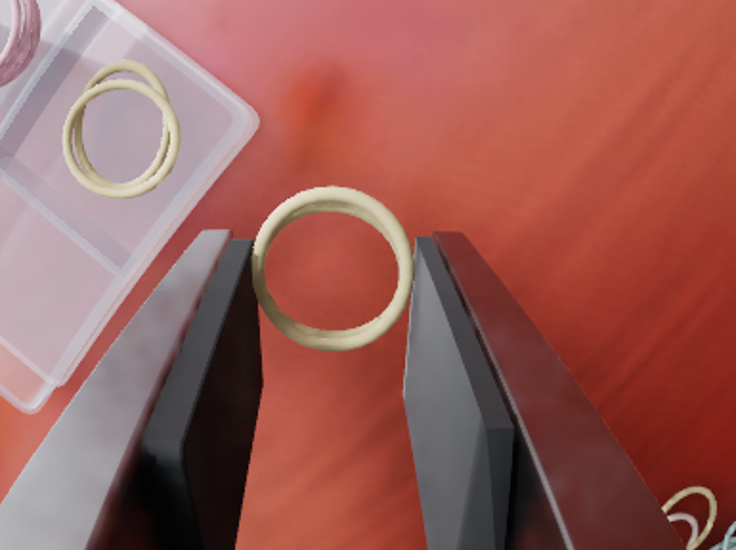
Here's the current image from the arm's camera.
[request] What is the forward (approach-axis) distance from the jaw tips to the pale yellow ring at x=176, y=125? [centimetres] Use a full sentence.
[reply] Along the tool axis, the pale yellow ring at x=176, y=125 sits beyond the tool tip by 2.2 cm.
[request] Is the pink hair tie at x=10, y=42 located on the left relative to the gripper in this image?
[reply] yes
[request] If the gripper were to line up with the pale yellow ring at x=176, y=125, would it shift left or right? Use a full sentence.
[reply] Relative to the end effector, the pale yellow ring at x=176, y=125 falls on the left.
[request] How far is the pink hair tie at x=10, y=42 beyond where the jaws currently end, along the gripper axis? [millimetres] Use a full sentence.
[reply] The approach-axis offset between the TCP and the pink hair tie at x=10, y=42 is 20 mm.
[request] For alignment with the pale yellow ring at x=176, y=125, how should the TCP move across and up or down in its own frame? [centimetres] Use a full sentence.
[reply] The alignment correction needed for the pale yellow ring at x=176, y=125 in the gripper frame is 2.5 cm to the left and 2.3 cm up.
